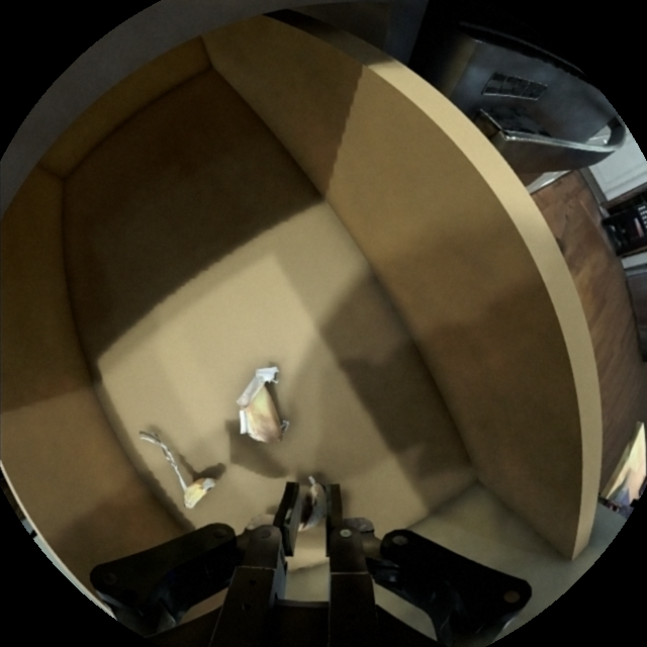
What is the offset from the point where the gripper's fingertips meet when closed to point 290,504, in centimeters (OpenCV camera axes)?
(-0.9, -1.3, -2.1)

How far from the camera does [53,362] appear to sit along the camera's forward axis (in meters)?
0.10

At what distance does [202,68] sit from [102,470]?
1.258 ft

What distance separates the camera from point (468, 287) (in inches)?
2.55

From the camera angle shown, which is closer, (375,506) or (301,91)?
(301,91)

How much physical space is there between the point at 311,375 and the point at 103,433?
0.17 metres

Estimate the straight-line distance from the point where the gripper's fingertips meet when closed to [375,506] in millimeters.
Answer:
53

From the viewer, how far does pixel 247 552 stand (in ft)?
0.19

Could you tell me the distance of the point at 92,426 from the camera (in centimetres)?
11.4

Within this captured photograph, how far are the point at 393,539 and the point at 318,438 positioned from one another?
0.08m

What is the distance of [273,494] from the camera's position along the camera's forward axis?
132 mm

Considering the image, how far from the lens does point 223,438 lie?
13.4 centimetres

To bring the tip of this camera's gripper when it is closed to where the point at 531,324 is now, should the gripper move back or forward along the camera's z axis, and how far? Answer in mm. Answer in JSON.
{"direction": "back", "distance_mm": 66}

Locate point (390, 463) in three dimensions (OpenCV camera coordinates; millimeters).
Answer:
(42, 87, 134)

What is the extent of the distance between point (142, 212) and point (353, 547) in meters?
0.23

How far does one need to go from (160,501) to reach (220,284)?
0.18 meters

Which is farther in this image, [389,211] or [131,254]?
[131,254]

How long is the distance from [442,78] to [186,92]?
250mm

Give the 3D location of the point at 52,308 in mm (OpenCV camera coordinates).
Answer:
(-218, -12, 114)

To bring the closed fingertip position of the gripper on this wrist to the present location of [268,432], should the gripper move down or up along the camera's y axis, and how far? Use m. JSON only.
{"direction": "up", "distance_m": 0.039}

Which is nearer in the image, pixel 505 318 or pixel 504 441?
pixel 505 318

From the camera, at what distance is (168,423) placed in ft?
0.44

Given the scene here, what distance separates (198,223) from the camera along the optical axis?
0.14 m

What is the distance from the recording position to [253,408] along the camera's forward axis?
117 mm

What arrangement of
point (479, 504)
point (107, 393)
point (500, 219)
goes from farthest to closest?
point (107, 393)
point (479, 504)
point (500, 219)

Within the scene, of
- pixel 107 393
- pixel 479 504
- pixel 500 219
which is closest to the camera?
pixel 500 219

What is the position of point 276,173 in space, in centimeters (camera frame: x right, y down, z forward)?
(-3.1, -9.9, 14.3)
